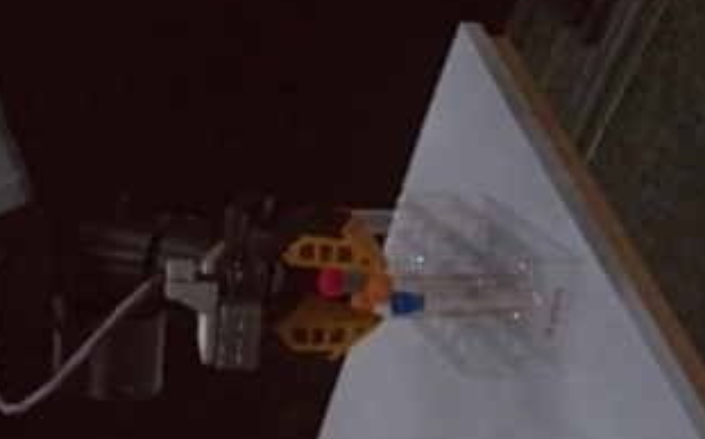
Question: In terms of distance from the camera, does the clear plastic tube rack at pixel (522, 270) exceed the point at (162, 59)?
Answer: no

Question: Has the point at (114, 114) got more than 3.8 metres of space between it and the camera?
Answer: no

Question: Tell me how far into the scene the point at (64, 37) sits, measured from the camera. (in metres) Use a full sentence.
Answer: From the look of it, the point at (64, 37) is 1.83 metres from the camera.

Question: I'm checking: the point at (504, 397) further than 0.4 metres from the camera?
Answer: yes

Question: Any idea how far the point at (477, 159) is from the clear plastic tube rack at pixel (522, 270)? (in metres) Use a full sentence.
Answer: The point at (477, 159) and the clear plastic tube rack at pixel (522, 270) sit about 0.19 metres from each other.

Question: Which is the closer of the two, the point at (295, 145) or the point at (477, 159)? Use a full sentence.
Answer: Of the point at (295, 145) and the point at (477, 159), the lower depth value goes to the point at (477, 159).

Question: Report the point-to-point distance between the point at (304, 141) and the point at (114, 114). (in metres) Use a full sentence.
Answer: Between the point at (304, 141) and the point at (114, 114), the distance is 0.32 metres.

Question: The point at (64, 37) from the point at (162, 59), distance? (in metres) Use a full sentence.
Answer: Measured point to point, the point at (64, 37) and the point at (162, 59) are 0.15 metres apart.

